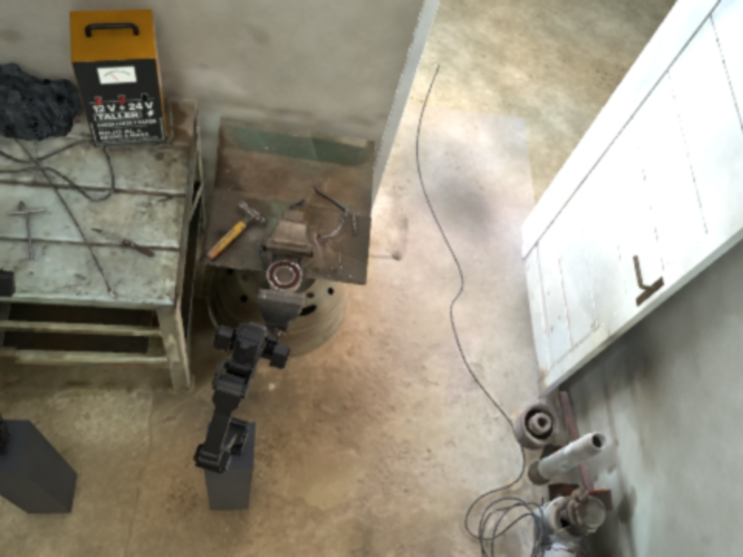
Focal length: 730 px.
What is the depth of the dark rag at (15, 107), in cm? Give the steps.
Real size: about 22.6 cm
Edges: (11, 137), (21, 70)
Apparent size = sqrt((21 - 11)^2 + (137 - 70)^2) = 68 px
Distance from the camera = focal length * real size / apparent size = 730 * 22.6 / 68 = 242.6 cm
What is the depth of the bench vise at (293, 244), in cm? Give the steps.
Real size: about 11.9 cm
Edges: (267, 241), (309, 246)
Apparent size = sqrt((309 - 267)^2 + (246 - 241)^2) = 42 px
Distance from the camera = focal length * real size / apparent size = 730 * 11.9 / 42 = 206.8 cm
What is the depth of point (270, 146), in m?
2.514
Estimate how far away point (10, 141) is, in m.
2.317
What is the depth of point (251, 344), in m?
1.710
